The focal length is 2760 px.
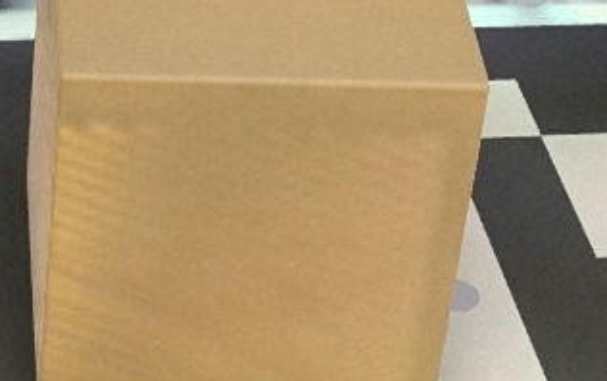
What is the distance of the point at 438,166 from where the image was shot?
381 mm

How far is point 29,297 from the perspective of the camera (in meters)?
0.423

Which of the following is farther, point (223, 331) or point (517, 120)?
point (517, 120)

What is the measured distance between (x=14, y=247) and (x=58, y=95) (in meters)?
0.069

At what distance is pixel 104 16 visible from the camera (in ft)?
1.238

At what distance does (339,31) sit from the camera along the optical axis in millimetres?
381

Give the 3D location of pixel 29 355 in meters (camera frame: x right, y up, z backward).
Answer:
(-0.041, -0.025, -0.412)

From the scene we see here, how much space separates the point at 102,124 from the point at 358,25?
39mm

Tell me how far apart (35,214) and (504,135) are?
0.306 ft

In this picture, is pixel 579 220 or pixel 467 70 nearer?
pixel 467 70

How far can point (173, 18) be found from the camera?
1.243 feet

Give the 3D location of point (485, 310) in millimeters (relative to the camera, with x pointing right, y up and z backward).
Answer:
(28, -19, -432)

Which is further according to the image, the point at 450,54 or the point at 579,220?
the point at 579,220

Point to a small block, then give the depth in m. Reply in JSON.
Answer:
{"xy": [239, 16], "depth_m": 0.381}

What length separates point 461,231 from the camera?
1.276 feet

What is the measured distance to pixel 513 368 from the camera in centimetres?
42.2

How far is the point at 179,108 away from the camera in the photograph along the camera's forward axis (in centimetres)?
37.1

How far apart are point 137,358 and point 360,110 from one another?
0.171 feet
